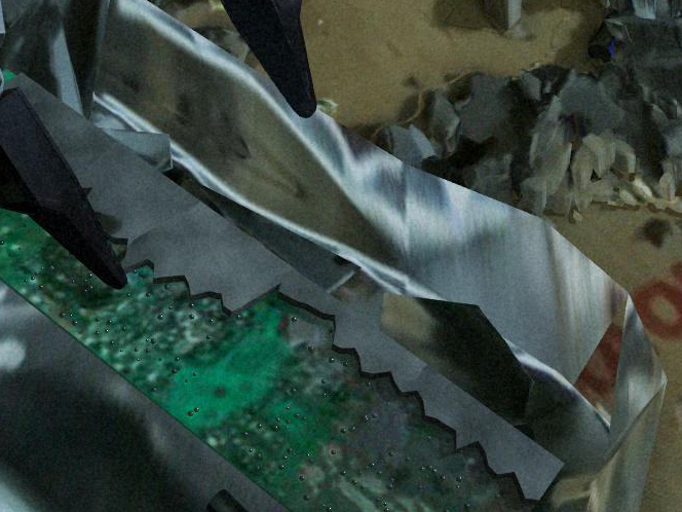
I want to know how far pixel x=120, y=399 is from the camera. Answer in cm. 35.7 cm
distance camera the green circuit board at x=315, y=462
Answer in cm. 33.3 cm
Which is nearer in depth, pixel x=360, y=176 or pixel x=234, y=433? pixel x=234, y=433
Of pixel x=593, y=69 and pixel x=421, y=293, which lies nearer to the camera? pixel x=421, y=293
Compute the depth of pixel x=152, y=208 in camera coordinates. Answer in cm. 37.1 cm
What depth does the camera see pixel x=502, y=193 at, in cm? 42.1 cm
